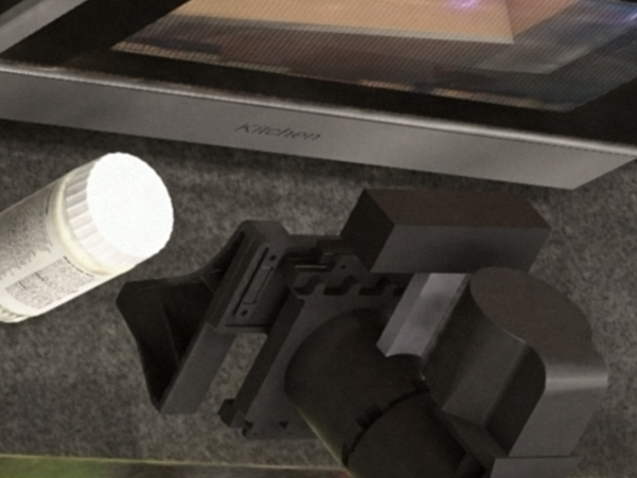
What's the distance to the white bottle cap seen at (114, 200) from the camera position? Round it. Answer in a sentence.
I'd estimate 7 ft.
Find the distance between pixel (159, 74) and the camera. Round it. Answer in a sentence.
That's 7 ft.
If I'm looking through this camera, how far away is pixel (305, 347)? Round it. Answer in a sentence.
Pixel (305, 347) sits about 6 ft away.
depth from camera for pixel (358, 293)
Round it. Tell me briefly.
Around 6 ft.
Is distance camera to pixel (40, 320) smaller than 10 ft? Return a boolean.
True
